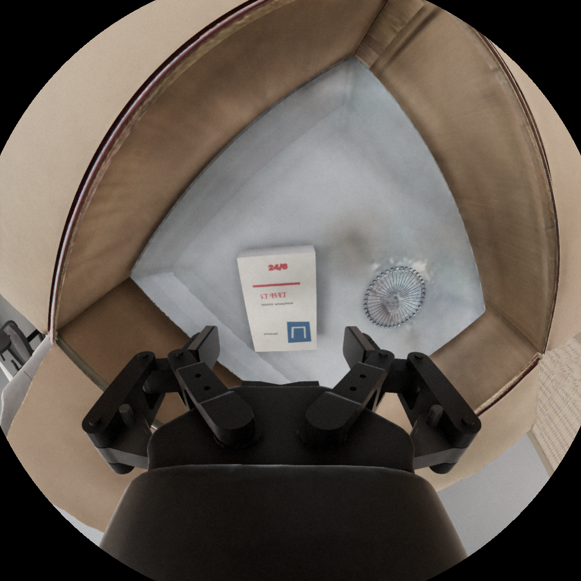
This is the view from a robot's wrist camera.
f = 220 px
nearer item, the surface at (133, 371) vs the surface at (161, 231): The surface at (133, 371).
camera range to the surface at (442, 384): 7cm.
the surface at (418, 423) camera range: 6cm.
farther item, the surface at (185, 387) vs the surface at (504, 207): The surface at (504, 207).
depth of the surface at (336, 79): 12cm.
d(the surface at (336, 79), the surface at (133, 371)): 23cm.
